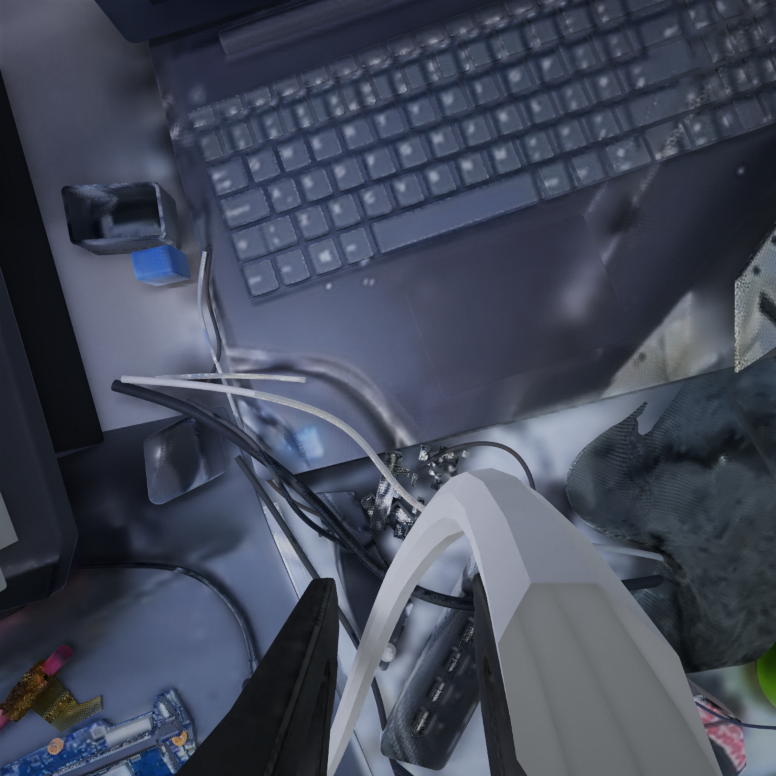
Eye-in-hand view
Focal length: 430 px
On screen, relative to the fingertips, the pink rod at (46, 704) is lower.
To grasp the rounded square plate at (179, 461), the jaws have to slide left.
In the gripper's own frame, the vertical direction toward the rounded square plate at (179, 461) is down.
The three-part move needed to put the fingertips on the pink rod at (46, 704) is 21 cm left, 21 cm down and 8 cm forward.
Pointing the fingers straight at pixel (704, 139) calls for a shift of 17 cm right and 9 cm up.
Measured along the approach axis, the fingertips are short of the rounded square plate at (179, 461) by 12 cm.
